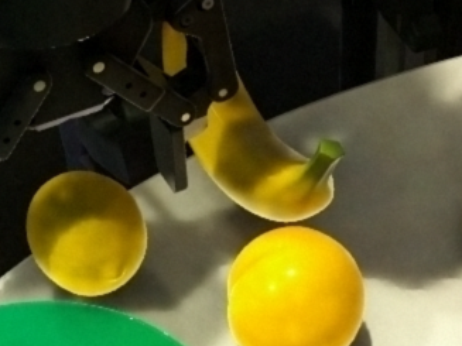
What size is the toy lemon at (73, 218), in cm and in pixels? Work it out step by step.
Physical size ~ 5.8 cm
Edges: (41, 186), (131, 276)
Apparent size = sqrt((131 - 41)**2 + (276 - 186)**2) = 127 px
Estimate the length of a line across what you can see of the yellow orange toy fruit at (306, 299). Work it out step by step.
Physical size ~ 5.7 cm
Edges: (228, 299), (365, 299)
Apparent size = 365 - 228 = 137 px
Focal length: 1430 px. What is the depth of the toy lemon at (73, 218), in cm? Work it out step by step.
Depth = focal length * physical size / apparent size = 1430 * 5.8 / 127 = 65.3 cm
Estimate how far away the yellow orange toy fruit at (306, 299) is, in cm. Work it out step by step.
Depth = focal length * physical size / apparent size = 1430 * 5.7 / 137 = 59.5 cm
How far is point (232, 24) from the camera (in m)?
2.07
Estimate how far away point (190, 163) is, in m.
0.72
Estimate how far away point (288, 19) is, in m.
2.06
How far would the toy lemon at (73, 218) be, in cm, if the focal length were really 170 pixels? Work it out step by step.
Depth = focal length * physical size / apparent size = 170 * 5.8 / 127 = 7.8 cm
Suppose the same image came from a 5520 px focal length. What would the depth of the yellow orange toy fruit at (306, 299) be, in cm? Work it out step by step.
Depth = focal length * physical size / apparent size = 5520 * 5.7 / 137 = 229.7 cm
